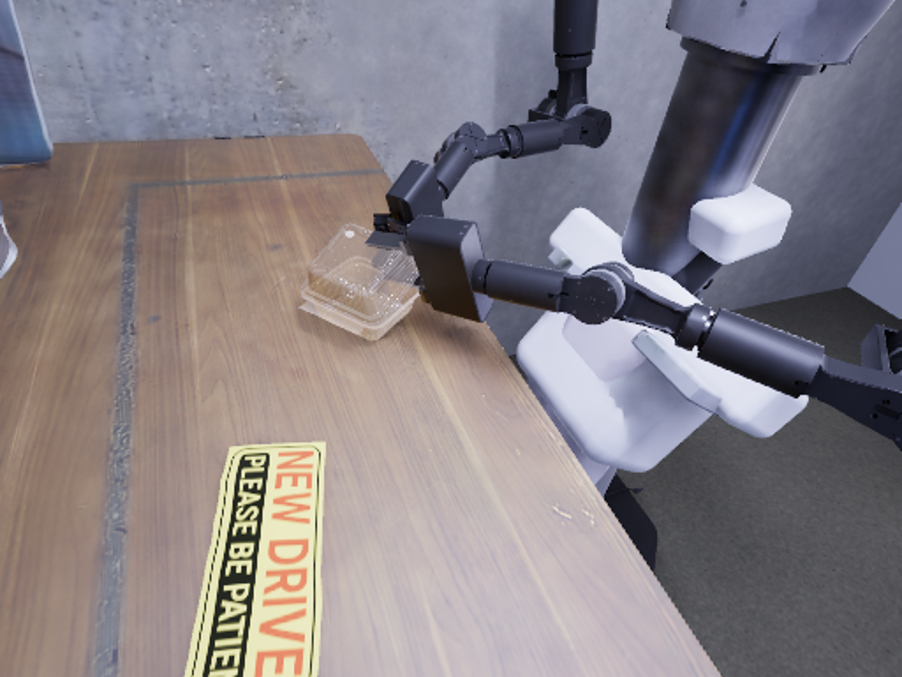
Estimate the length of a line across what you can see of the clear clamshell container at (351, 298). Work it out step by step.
Real size: about 15.0 cm
Opposite edges: (313, 257), (411, 308)
Size in the image = sqrt((411 - 313)^2 + (308 - 257)^2) = 110 px
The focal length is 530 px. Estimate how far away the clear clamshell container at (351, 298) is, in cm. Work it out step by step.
Depth = focal length * real size / size in the image = 530 * 15.0 / 110 = 72.3 cm
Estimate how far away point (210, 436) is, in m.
0.580
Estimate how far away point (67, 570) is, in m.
0.459
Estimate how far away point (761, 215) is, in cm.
76.6
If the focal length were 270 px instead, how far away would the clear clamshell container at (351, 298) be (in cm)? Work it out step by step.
Depth = focal length * real size / size in the image = 270 * 15.0 / 110 = 36.8 cm
